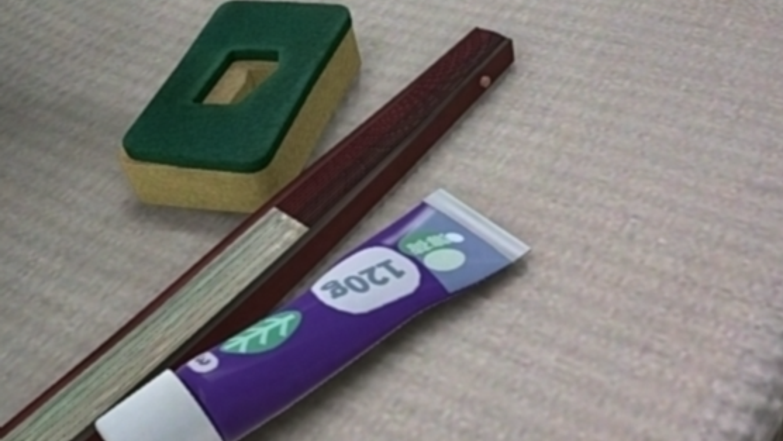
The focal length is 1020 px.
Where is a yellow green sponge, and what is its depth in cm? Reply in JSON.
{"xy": [269, 127], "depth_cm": 41.1}
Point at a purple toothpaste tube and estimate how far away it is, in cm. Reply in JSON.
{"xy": [469, 243], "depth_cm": 38.6}
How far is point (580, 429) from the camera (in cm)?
33.8
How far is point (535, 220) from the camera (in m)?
0.40
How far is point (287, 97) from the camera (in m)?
0.42
